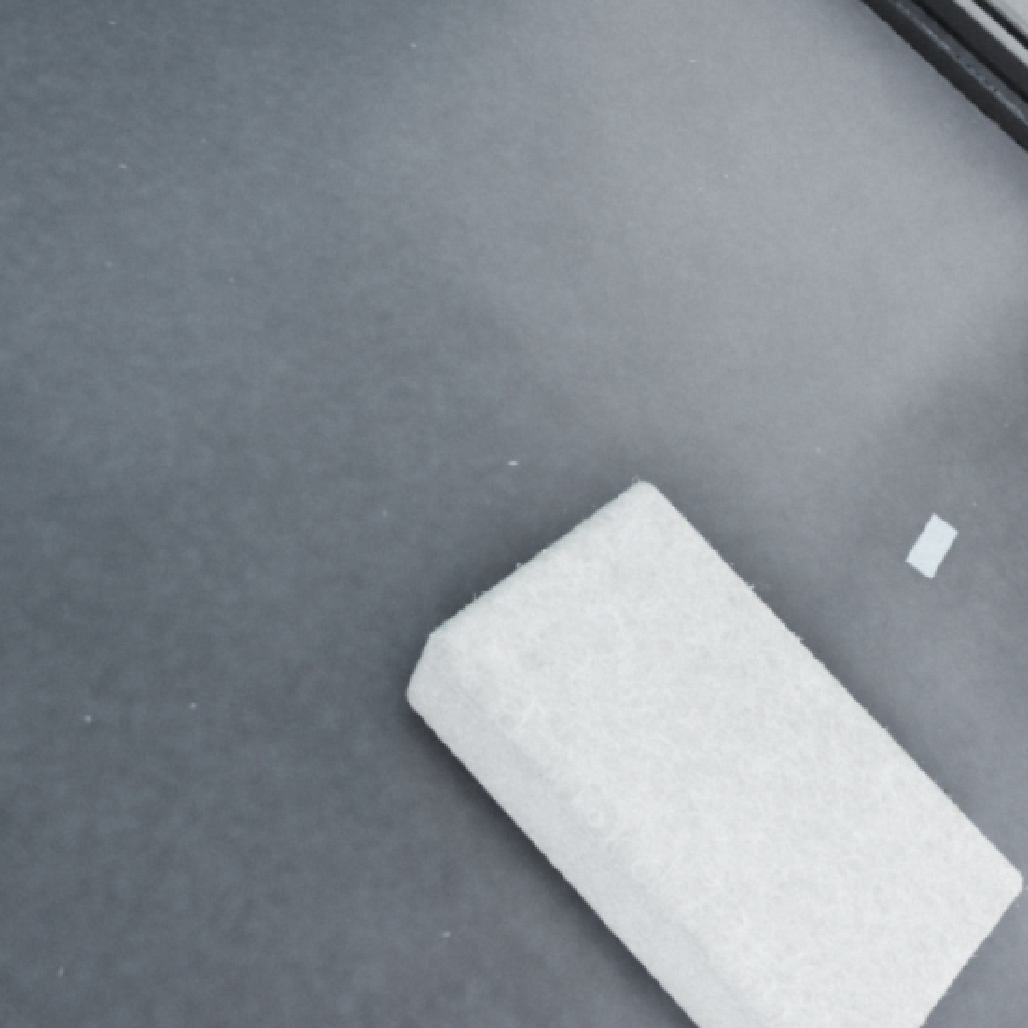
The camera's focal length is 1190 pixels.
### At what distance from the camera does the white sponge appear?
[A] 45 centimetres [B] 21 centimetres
B

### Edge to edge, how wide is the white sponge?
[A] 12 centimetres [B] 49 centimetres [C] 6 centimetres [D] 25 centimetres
C

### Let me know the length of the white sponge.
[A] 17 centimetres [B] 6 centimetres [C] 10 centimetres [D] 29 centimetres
C

